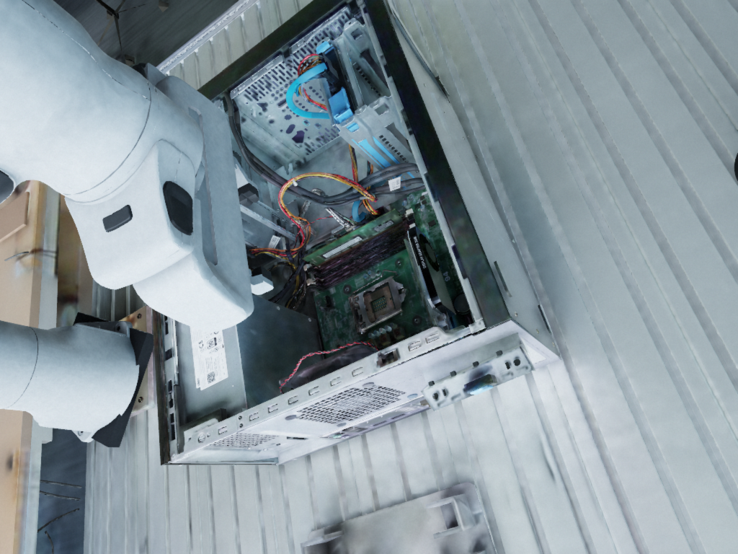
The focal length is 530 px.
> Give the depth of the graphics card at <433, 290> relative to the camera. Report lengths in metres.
Somewhere near 0.503 m.
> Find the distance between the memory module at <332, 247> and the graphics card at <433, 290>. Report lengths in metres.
Close to 0.180 m.
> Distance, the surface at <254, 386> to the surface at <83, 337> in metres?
Roughly 0.381 m.
